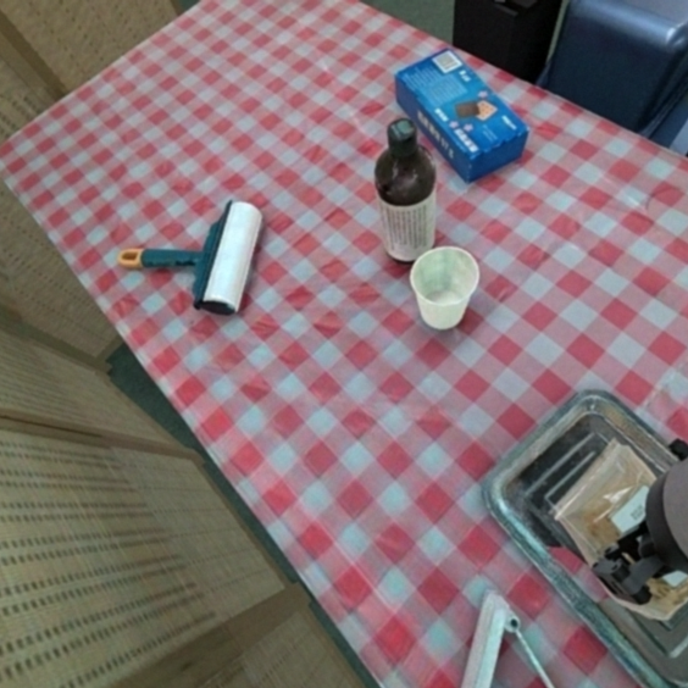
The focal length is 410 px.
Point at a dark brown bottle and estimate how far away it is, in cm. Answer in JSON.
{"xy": [411, 199], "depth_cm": 42.4}
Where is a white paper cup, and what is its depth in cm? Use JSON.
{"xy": [433, 283], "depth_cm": 51.0}
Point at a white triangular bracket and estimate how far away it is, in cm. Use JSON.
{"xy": [486, 636], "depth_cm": 34.1}
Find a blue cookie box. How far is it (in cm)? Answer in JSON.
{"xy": [440, 116], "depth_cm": 57.5}
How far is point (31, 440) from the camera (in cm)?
68.7
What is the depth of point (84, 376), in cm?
122.7
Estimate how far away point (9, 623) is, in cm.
43.3
